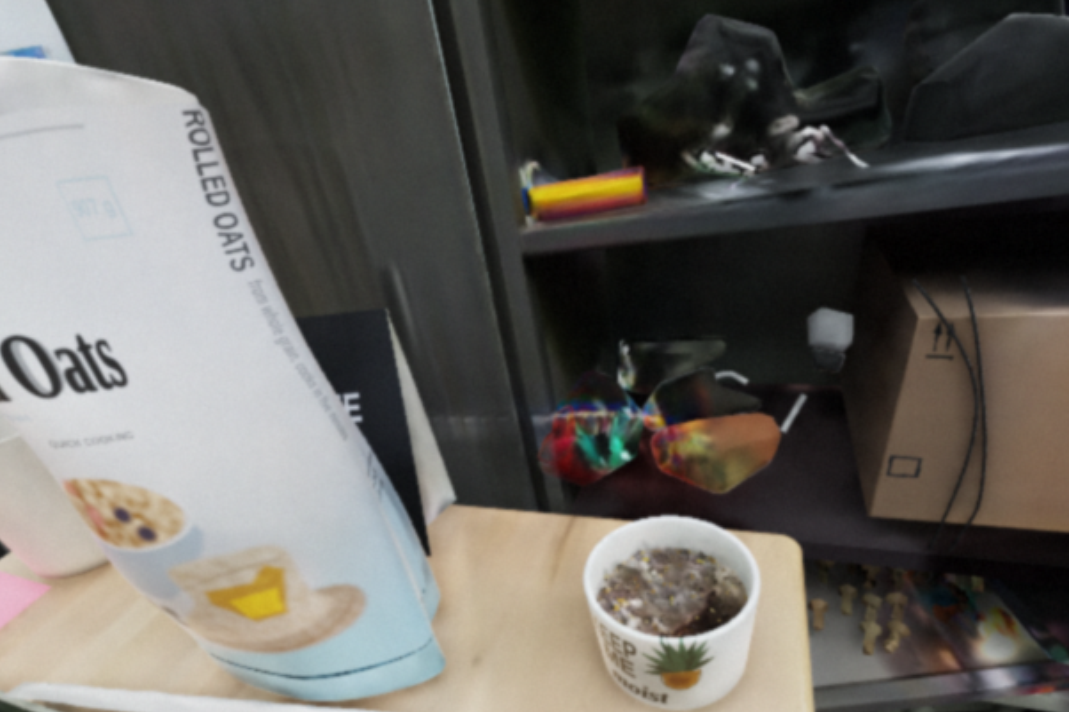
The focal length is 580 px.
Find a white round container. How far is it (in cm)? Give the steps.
Position in the image: (711, 677)
Edges: (672, 516), (672, 710)
Apparent span = 710 - 516 = 194 px
Physical span: about 9.2 cm
Distance from the camera = focal length * physical span / apparent span = 580 * 9.2 / 194 = 27.5 cm
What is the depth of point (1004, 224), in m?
0.755
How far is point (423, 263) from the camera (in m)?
0.639
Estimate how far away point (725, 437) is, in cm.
65.0
